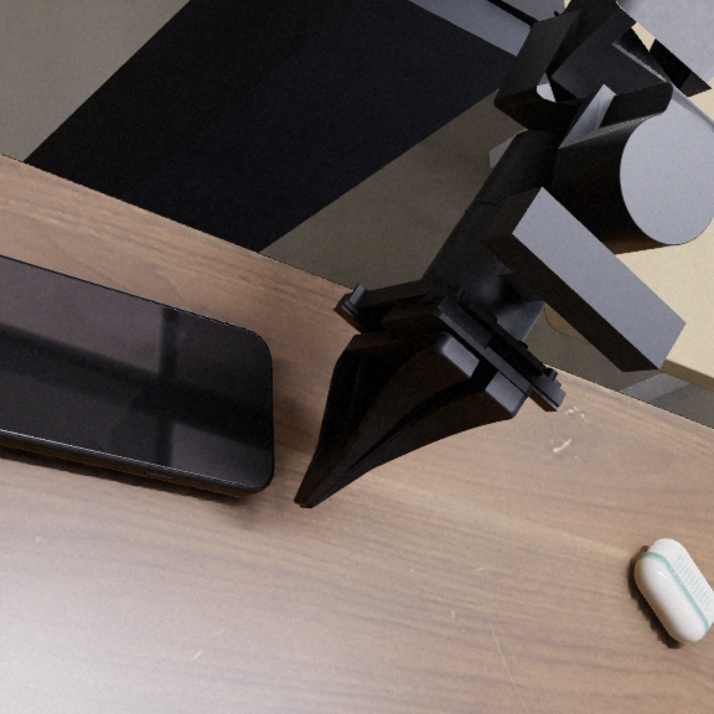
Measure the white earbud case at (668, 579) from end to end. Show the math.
Real size ~ 6.0 cm
Edge pixels: (648, 548), (705, 633)
Apparent size = sqrt((705 - 648)**2 + (633 - 548)**2) = 102 px
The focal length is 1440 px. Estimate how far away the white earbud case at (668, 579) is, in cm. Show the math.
Distance = focal length * real size / apparent size = 1440 * 6.0 / 102 = 84.7 cm
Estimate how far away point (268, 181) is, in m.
1.14
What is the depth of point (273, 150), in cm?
110.0
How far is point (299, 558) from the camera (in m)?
0.72
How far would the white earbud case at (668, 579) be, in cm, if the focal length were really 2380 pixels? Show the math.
Distance = focal length * real size / apparent size = 2380 * 6.0 / 102 = 140.0 cm
